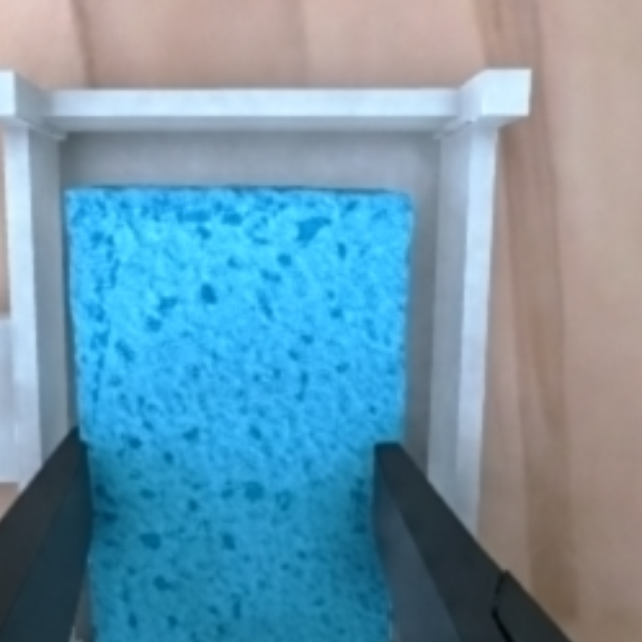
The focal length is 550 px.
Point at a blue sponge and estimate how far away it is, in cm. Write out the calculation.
Pixel: (179, 406)
Edge pixels: (79, 430), (401, 430)
Span in the image = 401 - 79 = 322 px
True span ~ 6.2 cm
Depth = focal length * true span / span in the image = 550 * 6.2 / 322 = 10.6 cm
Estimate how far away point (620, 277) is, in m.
0.14
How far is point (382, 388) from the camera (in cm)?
10.4
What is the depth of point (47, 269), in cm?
11.8
